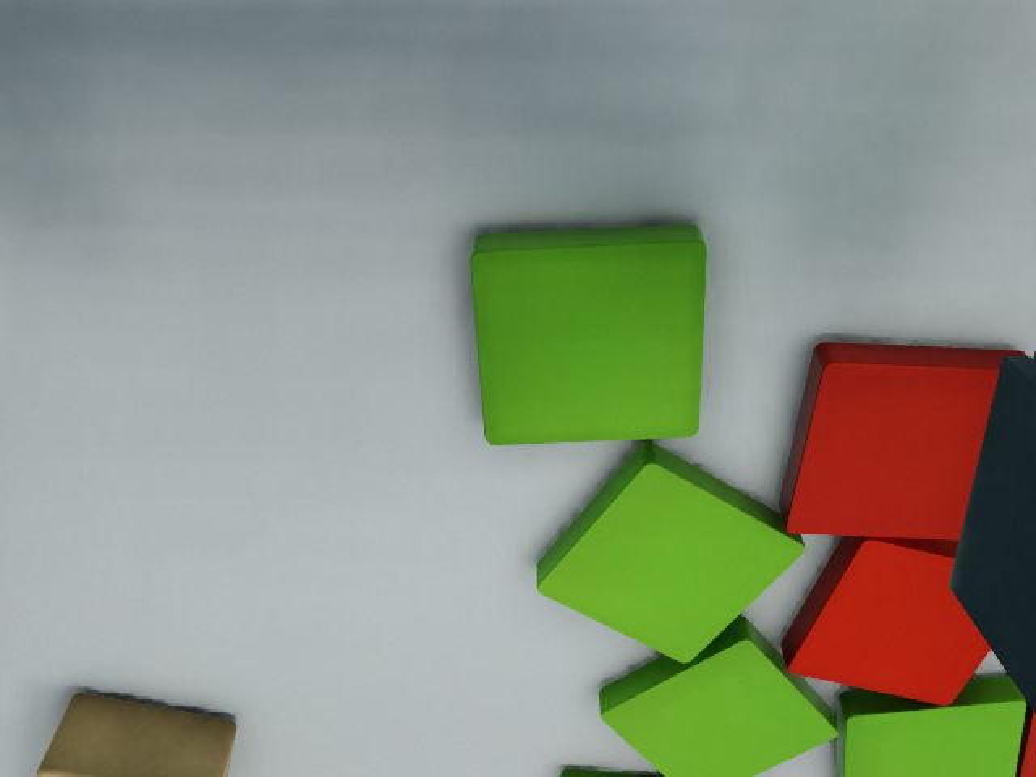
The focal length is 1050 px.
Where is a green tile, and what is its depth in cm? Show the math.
Location: (586, 300)
Edge pixels: (475, 339), (704, 330)
Size in pixels = √((704 − 475)² + (339 − 330)²) = 229 px
Real size ≈ 2.6 cm
Depth = focal length × real size / size in pixels = 1050 × 2.6 / 229 = 11.9 cm
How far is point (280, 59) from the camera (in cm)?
10.7
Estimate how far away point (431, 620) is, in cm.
14.9
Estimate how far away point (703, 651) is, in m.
0.15
